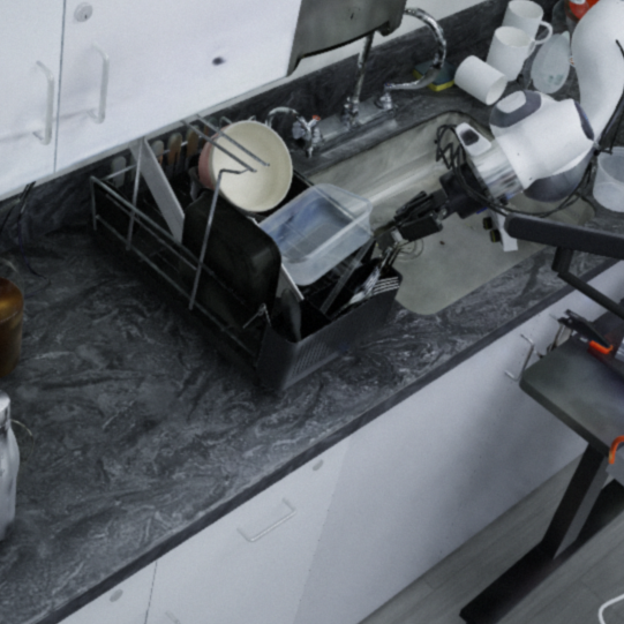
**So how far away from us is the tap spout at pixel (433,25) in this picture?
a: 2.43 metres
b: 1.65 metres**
a

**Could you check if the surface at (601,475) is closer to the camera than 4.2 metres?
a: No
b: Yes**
b

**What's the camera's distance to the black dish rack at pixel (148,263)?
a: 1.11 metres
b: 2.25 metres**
b

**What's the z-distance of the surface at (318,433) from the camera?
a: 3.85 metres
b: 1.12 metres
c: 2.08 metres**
c

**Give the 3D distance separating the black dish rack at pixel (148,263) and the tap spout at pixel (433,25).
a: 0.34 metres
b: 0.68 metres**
b

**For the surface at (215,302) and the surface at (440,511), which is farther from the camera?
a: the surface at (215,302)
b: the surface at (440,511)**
b

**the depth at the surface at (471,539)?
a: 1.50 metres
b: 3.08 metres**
b

